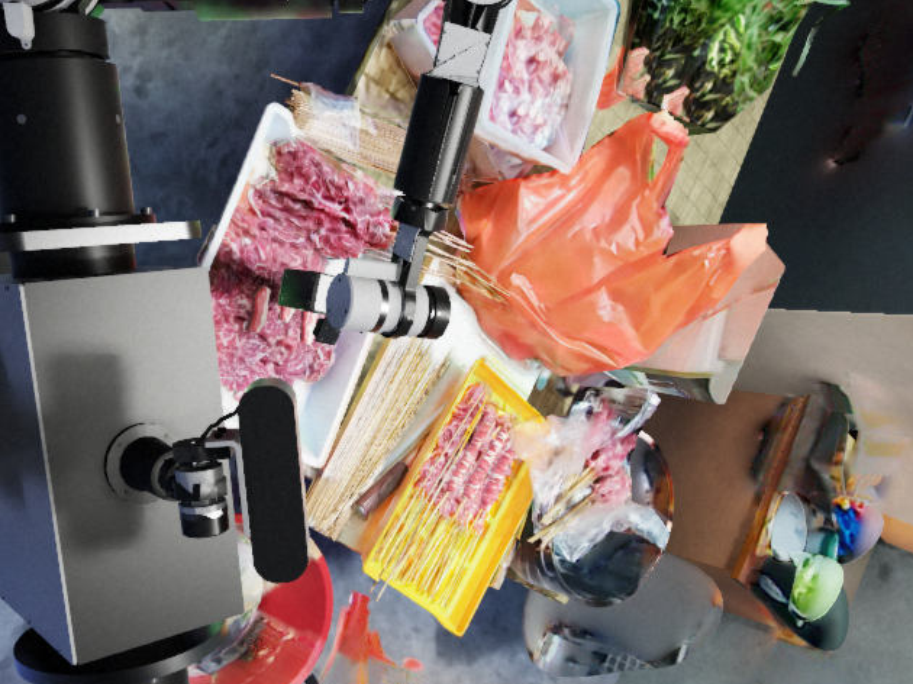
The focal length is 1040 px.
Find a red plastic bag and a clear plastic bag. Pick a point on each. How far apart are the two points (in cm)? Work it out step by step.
Red plastic bag: at (563, 277), depth ≈ 145.0 cm
Clear plastic bag: at (590, 423), depth ≈ 156.6 cm
Difference in the image plane ≈ 21.3 cm
Depth difference = 156.6 - 145.0 = 11.6 cm
Total distance = sqrt(difference in the image plane^2 + depth difference^2) = sqrt(21.3^2 + 11.6^2) = 24.3 cm
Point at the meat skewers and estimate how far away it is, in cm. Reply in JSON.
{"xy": [467, 513], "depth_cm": 152.1}
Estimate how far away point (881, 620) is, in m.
2.568
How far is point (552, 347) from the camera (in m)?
1.521
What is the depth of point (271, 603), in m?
2.063
